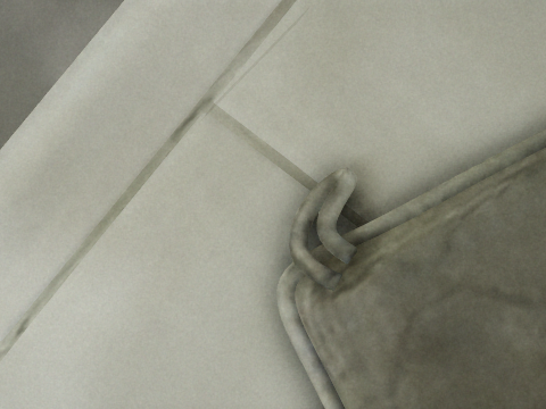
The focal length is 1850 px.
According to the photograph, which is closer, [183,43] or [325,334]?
[325,334]

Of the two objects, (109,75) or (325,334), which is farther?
(109,75)

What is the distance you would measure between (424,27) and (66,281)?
13.0 centimetres

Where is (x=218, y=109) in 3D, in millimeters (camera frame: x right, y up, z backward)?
(-16, 28, -552)

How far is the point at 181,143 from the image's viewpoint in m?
0.551

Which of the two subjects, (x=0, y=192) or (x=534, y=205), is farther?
(x=0, y=192)

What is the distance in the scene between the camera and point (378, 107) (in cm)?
54.5

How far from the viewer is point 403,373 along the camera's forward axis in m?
0.511

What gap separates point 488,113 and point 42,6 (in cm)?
105.5

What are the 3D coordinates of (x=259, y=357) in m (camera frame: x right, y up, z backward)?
(-0.004, -0.044, -0.534)

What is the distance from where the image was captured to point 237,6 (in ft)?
1.829

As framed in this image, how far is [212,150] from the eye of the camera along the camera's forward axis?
0.549 meters

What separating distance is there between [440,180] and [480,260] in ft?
0.107

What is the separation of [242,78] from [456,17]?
0.066 metres

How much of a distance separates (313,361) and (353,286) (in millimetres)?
24

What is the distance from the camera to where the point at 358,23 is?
55.1cm

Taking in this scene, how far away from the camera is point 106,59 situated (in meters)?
0.557

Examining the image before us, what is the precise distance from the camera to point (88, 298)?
0.545 m

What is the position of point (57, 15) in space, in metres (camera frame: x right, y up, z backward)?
(-0.181, 0.159, -1.550)

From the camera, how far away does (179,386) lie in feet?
1.756

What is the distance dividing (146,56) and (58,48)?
100.0cm
